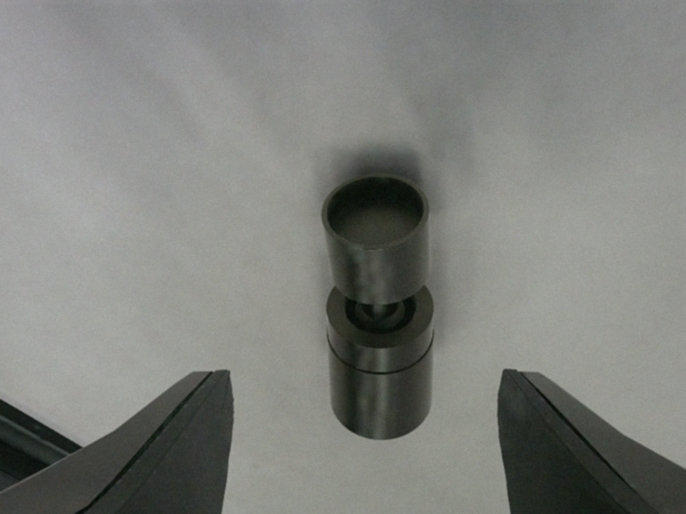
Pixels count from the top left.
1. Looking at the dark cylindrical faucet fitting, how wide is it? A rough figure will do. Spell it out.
Three centimetres.
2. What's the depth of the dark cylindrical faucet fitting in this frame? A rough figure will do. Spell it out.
Eighteen centimetres.
